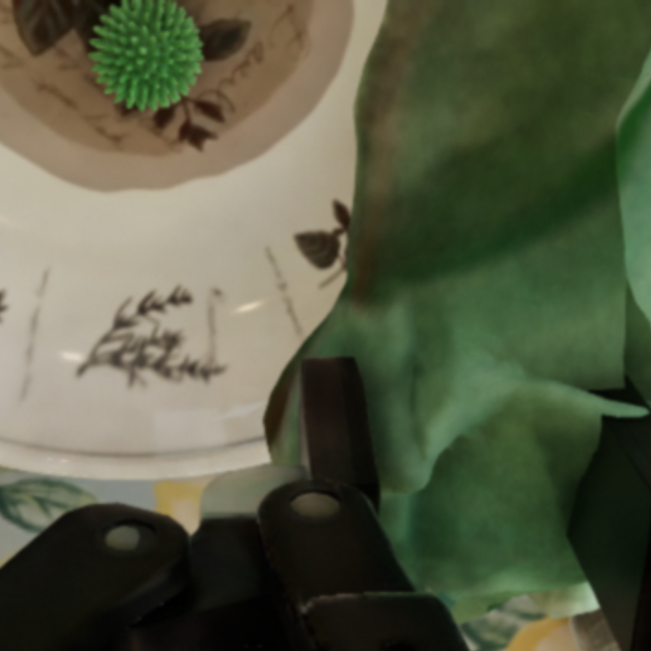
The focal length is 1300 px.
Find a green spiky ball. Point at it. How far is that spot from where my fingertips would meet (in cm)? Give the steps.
Where the fingertips would meet: pixel (451, 429), depth ≈ 17.4 cm
Green spiky ball: pixel (151, 35), depth ≈ 43.3 cm
Ahead = object depth - fingertip depth = 43.3 - 17.4 = 25.9 cm
Right of the fingertips ≈ -6.1 cm
Down from the fingertips ≈ -11.1 cm
Distance = √(ahead² + right² + down²) = √(25.9² + (-6.1)² + (-11.1)²) = 28.8 cm
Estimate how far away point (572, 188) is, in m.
0.162
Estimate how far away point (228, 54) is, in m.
0.470
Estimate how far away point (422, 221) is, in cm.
17.0
